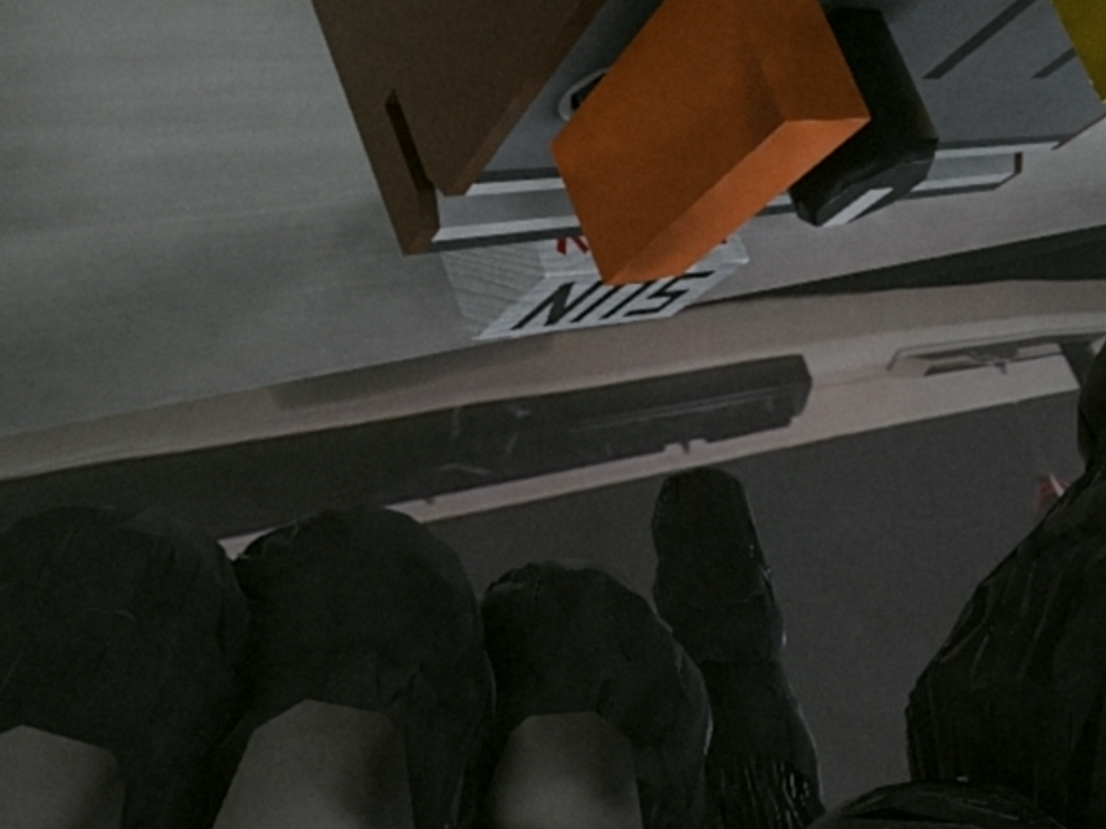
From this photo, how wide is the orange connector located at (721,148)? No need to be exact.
3 cm
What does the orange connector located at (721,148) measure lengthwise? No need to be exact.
4 cm
